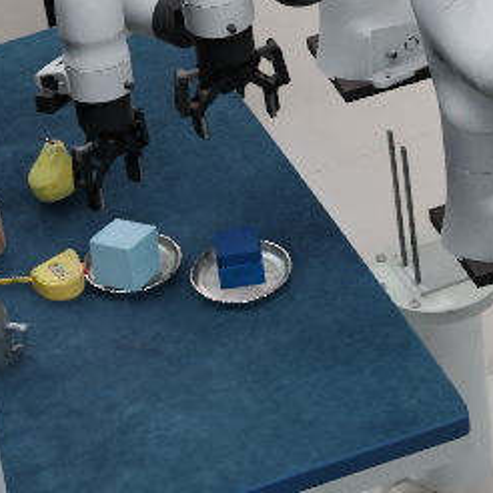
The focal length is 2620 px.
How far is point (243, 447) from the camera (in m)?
3.302
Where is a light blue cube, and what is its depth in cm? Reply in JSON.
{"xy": [131, 251], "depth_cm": 354.1}
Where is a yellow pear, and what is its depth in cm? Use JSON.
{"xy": [61, 185], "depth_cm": 376.2}
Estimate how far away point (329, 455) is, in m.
3.266
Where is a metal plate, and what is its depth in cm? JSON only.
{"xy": [277, 261], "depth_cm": 359.8}
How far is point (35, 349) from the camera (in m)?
3.525
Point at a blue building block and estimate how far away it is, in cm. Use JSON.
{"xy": [233, 265], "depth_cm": 354.2}
